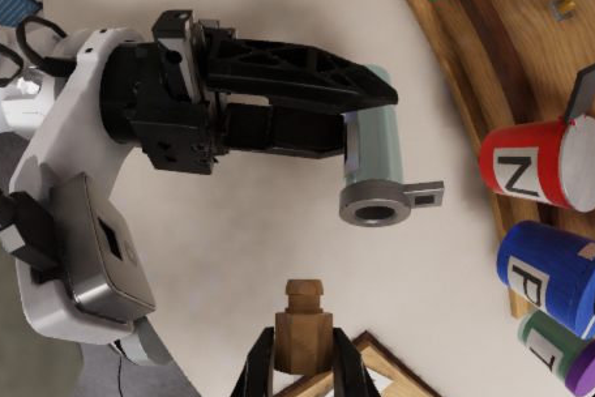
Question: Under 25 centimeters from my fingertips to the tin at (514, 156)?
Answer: Yes.

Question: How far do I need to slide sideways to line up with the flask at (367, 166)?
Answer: Approximately 2.3 centimeters right.

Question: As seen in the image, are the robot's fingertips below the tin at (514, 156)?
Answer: Yes.

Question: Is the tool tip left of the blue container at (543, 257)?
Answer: Yes.

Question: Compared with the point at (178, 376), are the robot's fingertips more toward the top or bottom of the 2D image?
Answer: The robot's fingertips are closer to the top edge than the point at (178, 376).

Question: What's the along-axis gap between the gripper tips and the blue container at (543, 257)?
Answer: Around 1.7 centimeters to go.

